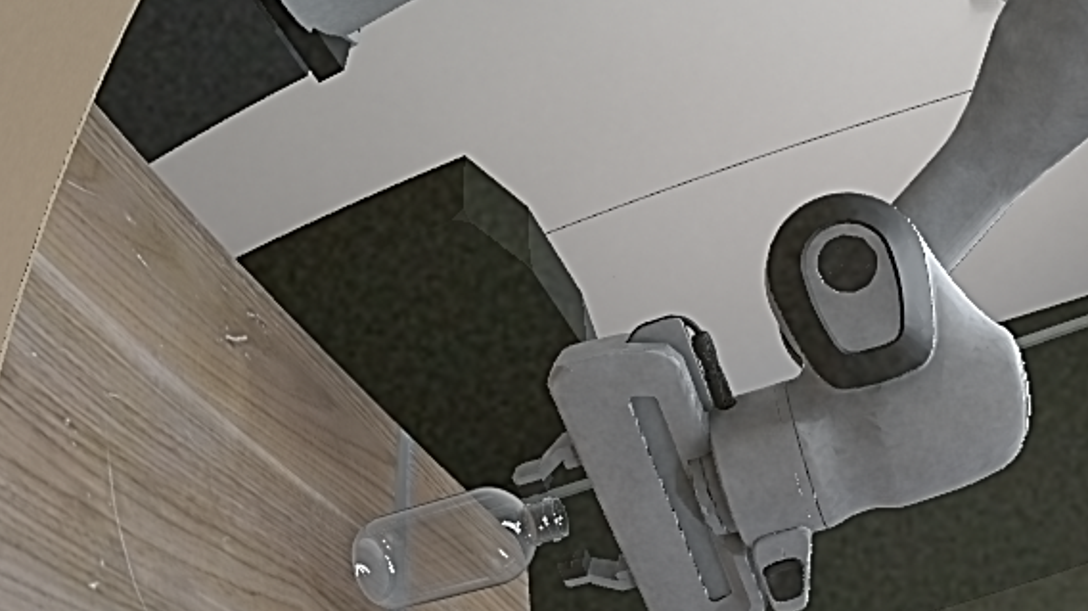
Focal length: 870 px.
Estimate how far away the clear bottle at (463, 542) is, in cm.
55.2
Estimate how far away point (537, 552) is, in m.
2.162
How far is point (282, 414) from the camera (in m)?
0.501
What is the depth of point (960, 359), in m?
0.445
